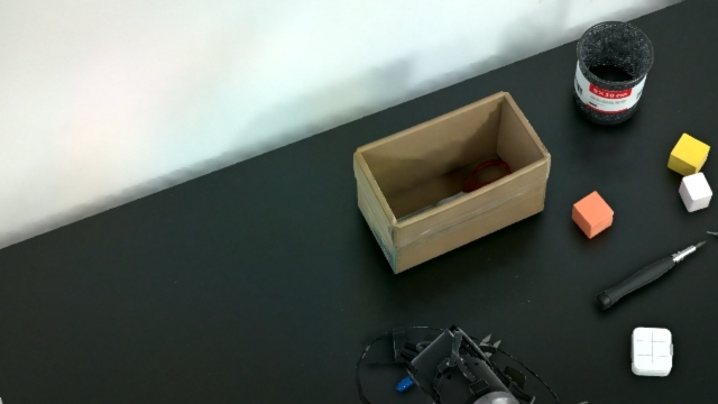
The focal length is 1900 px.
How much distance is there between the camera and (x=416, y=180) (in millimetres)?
2239

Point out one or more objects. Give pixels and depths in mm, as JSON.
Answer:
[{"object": "yellow block", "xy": [687, 159], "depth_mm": 2235}, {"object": "white block", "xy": [701, 196], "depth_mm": 2212}, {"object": "black screwdriver", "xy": [642, 276], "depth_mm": 2179}, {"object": "orange block", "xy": [595, 209], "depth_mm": 2202}, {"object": "white rounded case", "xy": [651, 340], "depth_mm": 2140}, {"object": "brown box", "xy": [439, 163], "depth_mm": 2228}]

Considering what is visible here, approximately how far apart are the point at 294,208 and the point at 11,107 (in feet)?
1.237

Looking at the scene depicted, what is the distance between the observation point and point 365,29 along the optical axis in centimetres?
219.1

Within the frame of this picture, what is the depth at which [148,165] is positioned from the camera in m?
2.252

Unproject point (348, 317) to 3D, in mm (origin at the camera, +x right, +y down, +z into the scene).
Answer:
(-12, 132, 2174)

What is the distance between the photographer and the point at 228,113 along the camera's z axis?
222.6 centimetres

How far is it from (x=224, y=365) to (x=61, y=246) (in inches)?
9.74

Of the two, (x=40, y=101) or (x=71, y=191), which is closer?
(x=40, y=101)

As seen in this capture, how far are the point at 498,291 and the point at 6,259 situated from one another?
57.3 cm

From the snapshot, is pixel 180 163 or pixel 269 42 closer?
pixel 269 42

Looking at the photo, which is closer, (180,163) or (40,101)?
(40,101)

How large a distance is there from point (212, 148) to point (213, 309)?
213 mm

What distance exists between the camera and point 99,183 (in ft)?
7.353

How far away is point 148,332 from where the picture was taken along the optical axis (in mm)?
2164

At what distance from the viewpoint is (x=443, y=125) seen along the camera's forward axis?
2.153 meters

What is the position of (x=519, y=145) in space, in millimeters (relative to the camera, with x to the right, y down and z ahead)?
(185, -65, 2183)

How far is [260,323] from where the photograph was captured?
85.42 inches
